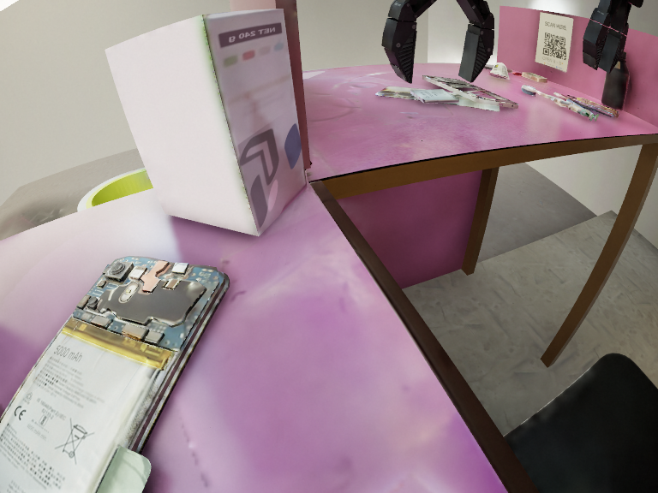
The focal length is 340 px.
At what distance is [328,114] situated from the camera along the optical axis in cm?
35.5

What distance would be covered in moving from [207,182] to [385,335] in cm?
11.4

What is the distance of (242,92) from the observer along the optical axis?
13.9cm

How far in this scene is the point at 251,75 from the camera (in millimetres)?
141

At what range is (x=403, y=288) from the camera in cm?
116.5

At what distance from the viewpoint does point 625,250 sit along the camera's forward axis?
1220mm

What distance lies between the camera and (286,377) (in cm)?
11.1

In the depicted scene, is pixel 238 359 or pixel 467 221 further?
pixel 467 221

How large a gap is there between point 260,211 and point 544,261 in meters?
1.40

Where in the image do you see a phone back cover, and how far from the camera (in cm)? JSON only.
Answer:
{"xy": [405, 95], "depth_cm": 40.5}

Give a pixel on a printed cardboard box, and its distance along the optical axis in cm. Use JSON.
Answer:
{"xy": [222, 171], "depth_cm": 15.5}

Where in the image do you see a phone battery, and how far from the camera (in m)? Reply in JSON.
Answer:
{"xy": [431, 98], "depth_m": 0.378}

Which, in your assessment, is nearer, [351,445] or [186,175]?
[351,445]

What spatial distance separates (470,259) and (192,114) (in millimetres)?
1168

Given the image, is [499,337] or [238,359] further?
[499,337]

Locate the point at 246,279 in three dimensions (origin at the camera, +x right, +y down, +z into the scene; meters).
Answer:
(-0.038, 0.015, 0.152)

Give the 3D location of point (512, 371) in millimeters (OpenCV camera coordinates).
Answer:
(545, 370, 856)

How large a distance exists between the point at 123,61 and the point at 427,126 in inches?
10.70

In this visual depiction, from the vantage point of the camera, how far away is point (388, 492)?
3.04 inches

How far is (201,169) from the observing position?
160 millimetres
